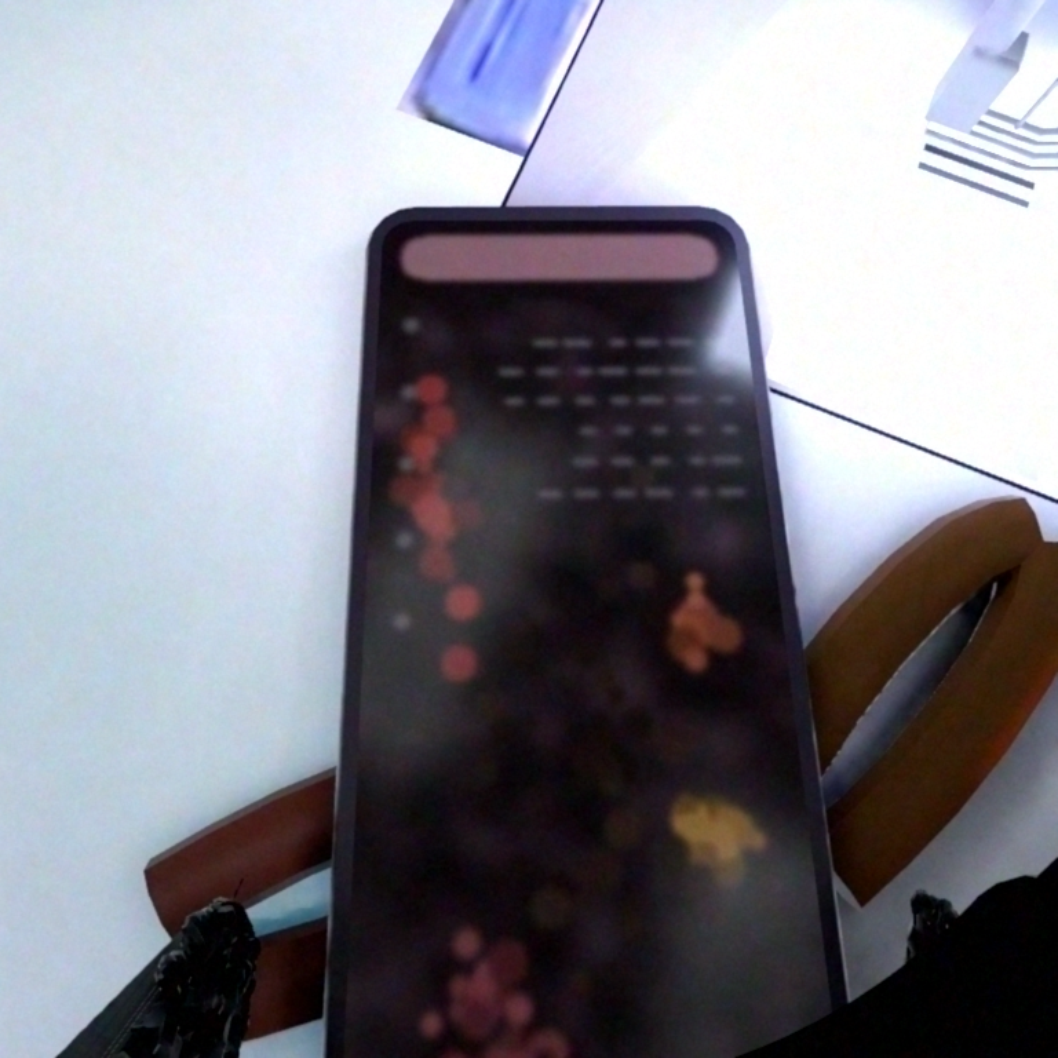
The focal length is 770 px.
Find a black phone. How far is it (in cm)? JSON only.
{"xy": [551, 887], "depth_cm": 11.4}
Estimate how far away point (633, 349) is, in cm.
14.3
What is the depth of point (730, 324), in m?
0.14
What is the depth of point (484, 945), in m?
0.11
